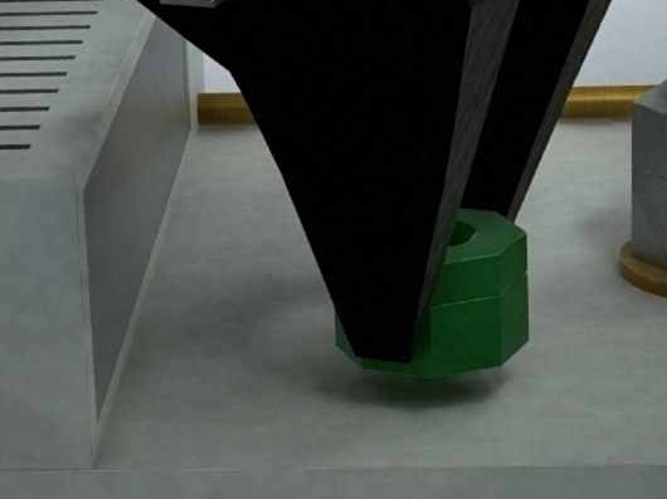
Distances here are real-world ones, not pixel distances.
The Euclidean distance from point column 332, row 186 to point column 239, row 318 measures 7 cm.
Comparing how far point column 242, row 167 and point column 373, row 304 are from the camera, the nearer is point column 373, row 304.
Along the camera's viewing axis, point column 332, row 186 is 48 cm out.
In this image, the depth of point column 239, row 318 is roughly 55 cm.
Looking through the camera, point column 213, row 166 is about 65 cm away.
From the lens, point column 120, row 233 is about 52 cm away.
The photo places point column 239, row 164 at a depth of 65 cm.
